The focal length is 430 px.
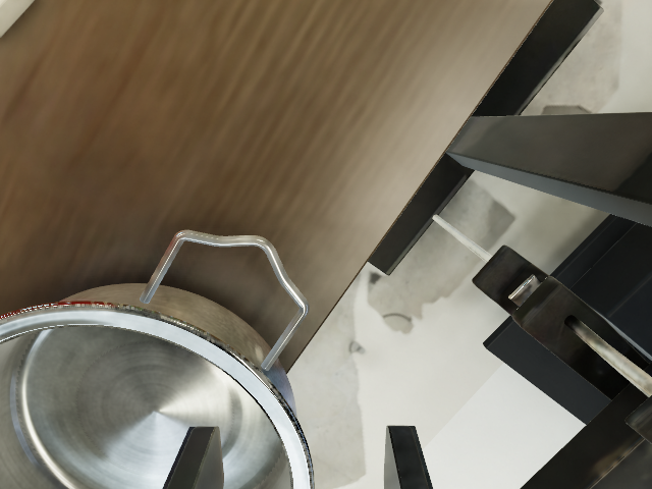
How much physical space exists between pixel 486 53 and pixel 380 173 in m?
0.039

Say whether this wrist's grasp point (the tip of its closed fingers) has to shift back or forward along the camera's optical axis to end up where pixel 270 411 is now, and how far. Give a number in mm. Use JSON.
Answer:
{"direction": "back", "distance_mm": 20}

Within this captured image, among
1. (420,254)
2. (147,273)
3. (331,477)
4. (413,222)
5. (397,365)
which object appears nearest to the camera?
(147,273)

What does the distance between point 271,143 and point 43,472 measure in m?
0.128

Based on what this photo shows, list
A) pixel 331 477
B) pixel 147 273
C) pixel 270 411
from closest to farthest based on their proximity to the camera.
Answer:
pixel 270 411 < pixel 147 273 < pixel 331 477

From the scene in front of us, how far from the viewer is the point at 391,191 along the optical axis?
0.118 meters

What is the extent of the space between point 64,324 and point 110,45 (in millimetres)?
68

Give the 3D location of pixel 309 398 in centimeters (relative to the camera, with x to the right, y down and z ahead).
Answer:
(-3.8, 34.5, 97.1)

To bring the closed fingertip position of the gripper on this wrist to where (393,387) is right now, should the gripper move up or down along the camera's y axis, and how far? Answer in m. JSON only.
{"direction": "down", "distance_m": 0.262}

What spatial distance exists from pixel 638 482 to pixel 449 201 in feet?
2.320

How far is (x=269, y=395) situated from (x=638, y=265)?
0.698m

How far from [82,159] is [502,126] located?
598mm

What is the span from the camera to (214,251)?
0.400 ft

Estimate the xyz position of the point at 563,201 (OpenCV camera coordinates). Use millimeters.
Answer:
(466, -85, 851)

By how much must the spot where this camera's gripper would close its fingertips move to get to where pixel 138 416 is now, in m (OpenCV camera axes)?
(-0.053, -0.004, 0.015)

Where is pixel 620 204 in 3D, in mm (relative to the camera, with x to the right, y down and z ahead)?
(229, -31, 337)

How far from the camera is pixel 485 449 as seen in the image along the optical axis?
1022 mm

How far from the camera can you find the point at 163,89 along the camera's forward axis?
4.33 inches

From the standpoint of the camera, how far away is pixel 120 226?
0.393 ft

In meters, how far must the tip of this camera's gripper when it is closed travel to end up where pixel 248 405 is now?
0.024

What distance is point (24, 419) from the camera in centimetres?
13.5

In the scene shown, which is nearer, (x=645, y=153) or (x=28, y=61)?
(x=28, y=61)

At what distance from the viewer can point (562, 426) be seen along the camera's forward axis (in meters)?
1.007

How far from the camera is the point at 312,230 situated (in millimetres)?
121

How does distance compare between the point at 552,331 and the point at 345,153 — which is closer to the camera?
the point at 345,153

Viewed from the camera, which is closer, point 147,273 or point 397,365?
point 147,273

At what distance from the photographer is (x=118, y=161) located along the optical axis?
4.52 inches
